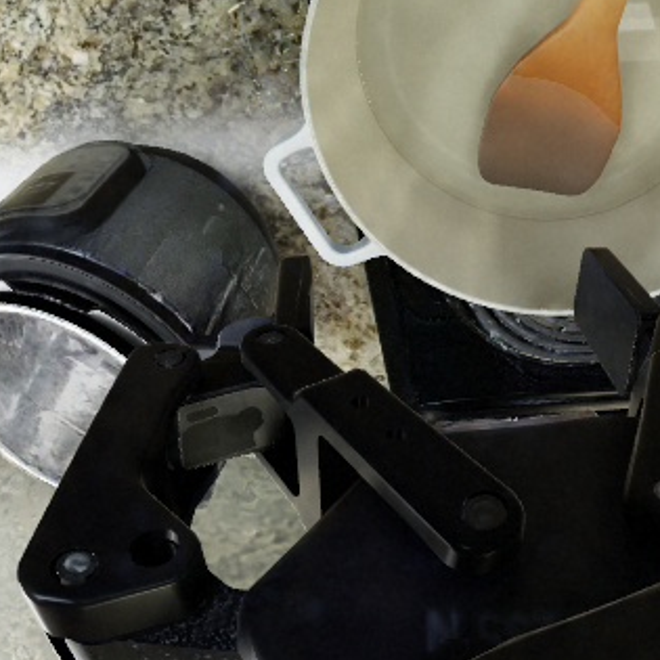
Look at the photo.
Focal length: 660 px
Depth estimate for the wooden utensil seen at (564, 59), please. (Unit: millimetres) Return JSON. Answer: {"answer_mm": 318}
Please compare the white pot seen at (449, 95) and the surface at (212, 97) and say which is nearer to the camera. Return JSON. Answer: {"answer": "white pot seen at (449, 95)"}
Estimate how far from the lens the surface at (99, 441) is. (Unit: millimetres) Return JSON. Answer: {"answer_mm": 94}
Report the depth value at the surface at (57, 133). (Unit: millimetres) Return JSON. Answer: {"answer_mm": 524}
